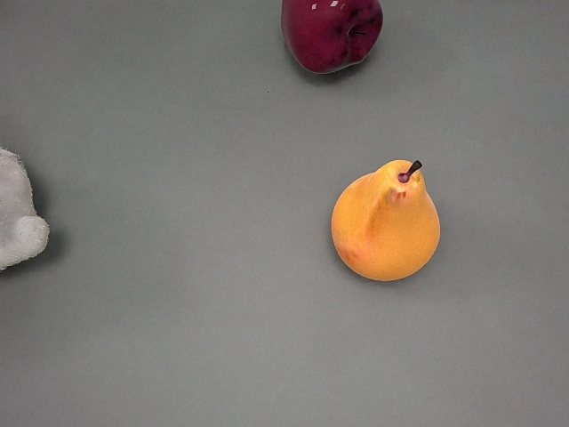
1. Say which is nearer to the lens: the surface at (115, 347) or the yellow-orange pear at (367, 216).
yellow-orange pear at (367, 216)
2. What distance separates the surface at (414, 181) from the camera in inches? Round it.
11
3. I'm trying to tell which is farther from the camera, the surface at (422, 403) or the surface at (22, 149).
surface at (22, 149)
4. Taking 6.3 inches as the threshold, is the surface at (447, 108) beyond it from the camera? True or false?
True.
